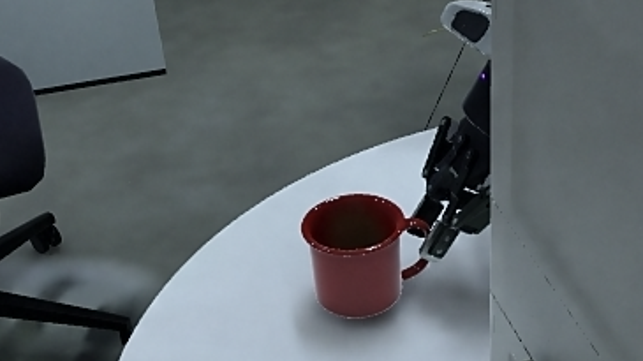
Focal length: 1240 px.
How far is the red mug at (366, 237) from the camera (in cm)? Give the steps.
Actual span: about 11.0 cm
Opposite edges: (357, 194), (383, 311)
Span in the image = sqrt((383 - 357)^2 + (311 - 194)^2) = 120 px
Distance from the camera = focal length * actual span / span in the image = 1240 * 11.0 / 120 = 113.7 cm
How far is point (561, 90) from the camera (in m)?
0.535
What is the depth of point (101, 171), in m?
2.825
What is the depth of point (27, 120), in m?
2.051
